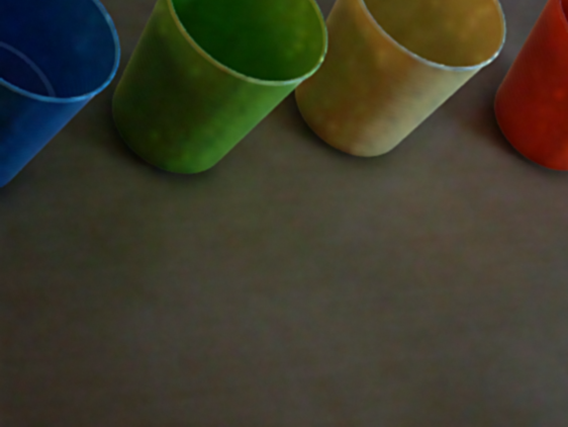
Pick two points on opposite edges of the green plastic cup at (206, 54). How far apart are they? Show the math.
Actual size ≈ 6.8 cm
Edges: (156, 1), (264, 117)
Apparent size = √((264 − 156)² + (117 − 1)²) = 158 px
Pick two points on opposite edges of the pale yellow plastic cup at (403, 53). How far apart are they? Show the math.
Actual size ≈ 6.8 cm
Edges: (327, 17), (464, 82)
Apparent size = √((464 − 327)² + (82 − 17)²) = 152 px
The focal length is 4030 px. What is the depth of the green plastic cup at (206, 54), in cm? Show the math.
Distance = focal length × actual size ÷ apparent size = 4030 × 6.8 ÷ 158 = 173.4 cm
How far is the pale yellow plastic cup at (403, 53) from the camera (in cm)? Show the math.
Distance = focal length × actual size ÷ apparent size = 4030 × 6.8 ÷ 152 = 180.3 cm
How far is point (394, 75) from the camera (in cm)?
175.8
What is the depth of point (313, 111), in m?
1.797
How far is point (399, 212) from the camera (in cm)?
180.1
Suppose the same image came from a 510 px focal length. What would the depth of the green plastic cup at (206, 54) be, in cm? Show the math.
Distance = focal length × actual size ÷ apparent size = 510 × 6.8 ÷ 158 = 21.9 cm
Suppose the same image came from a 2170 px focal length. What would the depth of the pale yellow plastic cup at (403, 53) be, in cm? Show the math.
Distance = focal length × actual size ÷ apparent size = 2170 × 6.8 ÷ 152 = 97.1 cm
